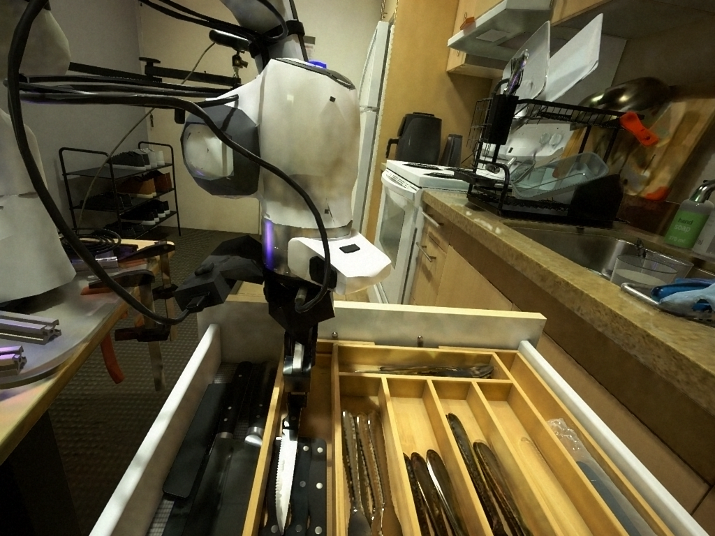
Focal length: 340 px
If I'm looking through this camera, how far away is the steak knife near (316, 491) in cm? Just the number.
31.9

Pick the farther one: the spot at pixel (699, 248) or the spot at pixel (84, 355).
spot at pixel (699, 248)

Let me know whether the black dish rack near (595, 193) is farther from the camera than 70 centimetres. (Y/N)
Y

